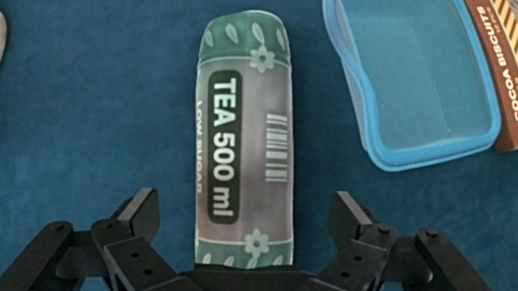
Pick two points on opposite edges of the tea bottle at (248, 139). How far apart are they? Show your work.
True span ≈ 5.4 cm
Edges: (196, 139), (292, 139)
Span in pixels = 292 - 196 = 96 px
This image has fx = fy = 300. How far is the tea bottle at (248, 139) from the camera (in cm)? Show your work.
Depth = focal length * true span / span in pixels = 300 * 5.4 / 96 = 16.9 cm
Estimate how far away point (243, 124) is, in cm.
16.3
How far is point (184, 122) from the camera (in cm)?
21.9
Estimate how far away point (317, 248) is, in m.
0.201
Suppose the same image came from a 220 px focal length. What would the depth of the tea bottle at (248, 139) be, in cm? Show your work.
Depth = focal length * true span / span in pixels = 220 * 5.4 / 96 = 12.4 cm
